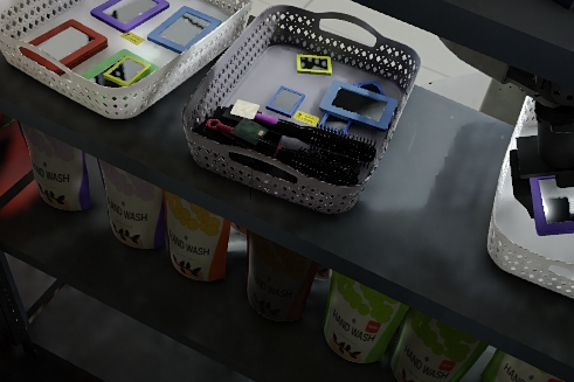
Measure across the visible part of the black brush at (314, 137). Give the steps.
Real size ~ 23.6 cm
Opposite edges: (216, 108), (375, 156)
Size in the image = sqrt((375 - 216)**2 + (156 - 108)**2) = 166 px
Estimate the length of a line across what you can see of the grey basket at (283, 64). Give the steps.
Real size ~ 27.2 cm
Opposite edges: (214, 64), (390, 140)
Size in the image = sqrt((390 - 214)**2 + (140 - 64)**2) = 192 px
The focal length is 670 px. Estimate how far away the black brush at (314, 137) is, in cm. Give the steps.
Depth = focal length * real size / size in the image = 670 * 23.6 / 166 = 95.3 cm
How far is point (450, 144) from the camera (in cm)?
100.5
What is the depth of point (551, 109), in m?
0.720
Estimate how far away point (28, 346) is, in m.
1.521
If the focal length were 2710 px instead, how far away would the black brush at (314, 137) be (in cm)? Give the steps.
Depth = focal length * real size / size in the image = 2710 * 23.6 / 166 = 385.3 cm
